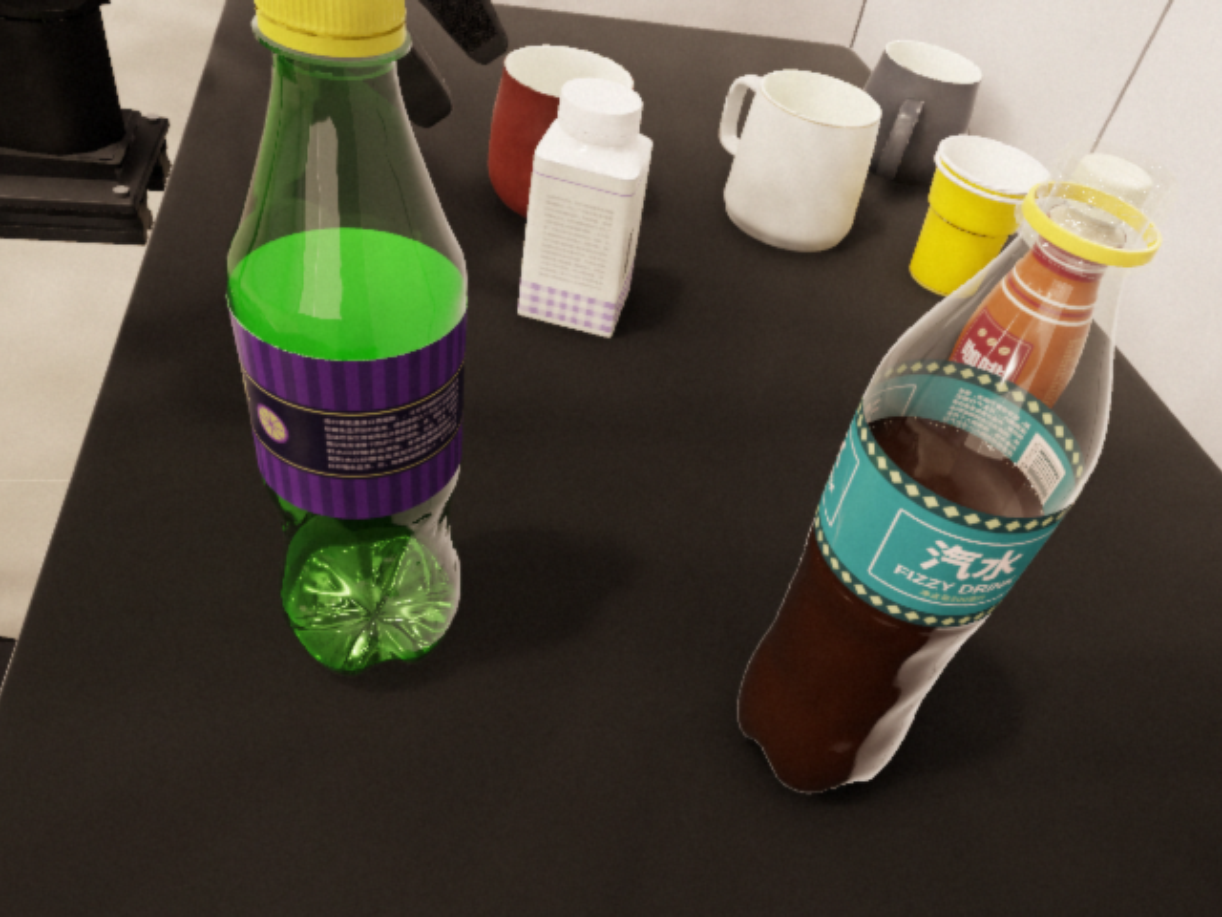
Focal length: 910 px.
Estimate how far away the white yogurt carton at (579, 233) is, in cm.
47.9
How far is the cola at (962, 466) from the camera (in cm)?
23.1
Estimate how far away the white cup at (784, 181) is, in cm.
63.2
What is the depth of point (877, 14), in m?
0.917
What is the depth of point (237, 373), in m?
0.438
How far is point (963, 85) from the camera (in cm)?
67.9
